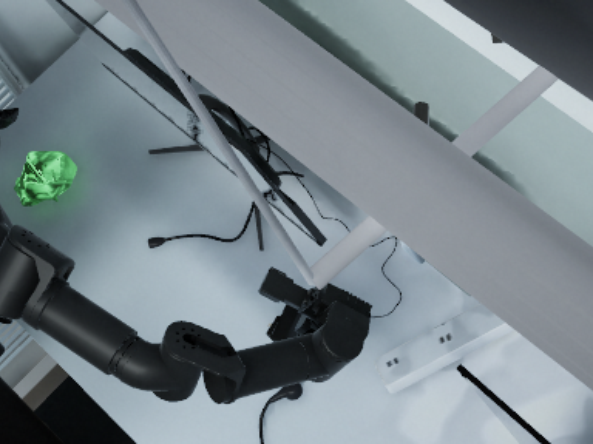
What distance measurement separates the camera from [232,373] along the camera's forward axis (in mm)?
3735

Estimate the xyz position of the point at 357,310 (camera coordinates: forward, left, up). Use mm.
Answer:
(3934, -100, -146)

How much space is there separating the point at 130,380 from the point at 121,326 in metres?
0.09

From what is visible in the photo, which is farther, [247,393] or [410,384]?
[410,384]

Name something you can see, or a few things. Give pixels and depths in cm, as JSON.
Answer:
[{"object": "green cloth", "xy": [51, 174], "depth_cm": 446.8}, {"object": "computer monitor", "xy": [141, 71], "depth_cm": 402.4}, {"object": "black cable", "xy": [153, 244], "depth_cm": 439.8}, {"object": "white power strip", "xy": [411, 370], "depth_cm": 407.5}]

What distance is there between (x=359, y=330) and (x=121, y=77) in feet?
2.81

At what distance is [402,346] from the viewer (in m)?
4.10

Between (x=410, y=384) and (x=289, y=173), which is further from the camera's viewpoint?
(x=289, y=173)

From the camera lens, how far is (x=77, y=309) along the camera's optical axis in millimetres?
3776

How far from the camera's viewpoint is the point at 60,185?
4.47 metres

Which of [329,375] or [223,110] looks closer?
[329,375]

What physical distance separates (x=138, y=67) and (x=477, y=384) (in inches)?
34.75

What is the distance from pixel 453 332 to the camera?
160.90 inches

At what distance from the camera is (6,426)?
4290 millimetres

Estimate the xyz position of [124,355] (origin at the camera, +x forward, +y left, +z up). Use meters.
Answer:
(3.755, 0.271, -0.210)

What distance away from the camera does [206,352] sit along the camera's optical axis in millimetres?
3742

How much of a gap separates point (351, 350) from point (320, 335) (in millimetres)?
55

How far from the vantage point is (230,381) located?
3.78m
